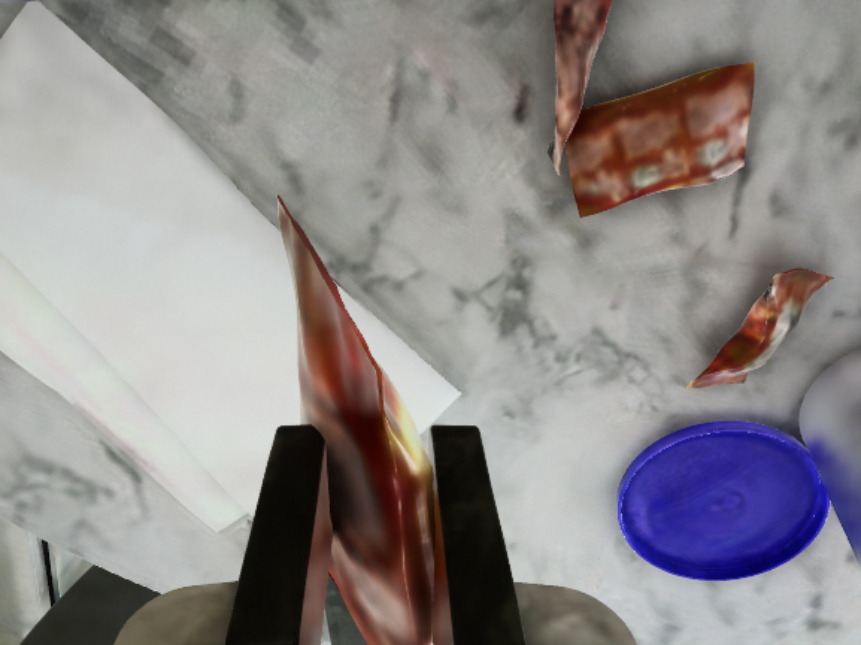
the reddish-brown wrapper near (642, 151) span across (inches): 1.4
camera proximity the sweet near (336, 378) vs the white folded sheet near (61, 194): sweet
true distance the white folded sheet near (61, 194) to the twisted reddish-brown packet near (734, 366) (inches): 10.8
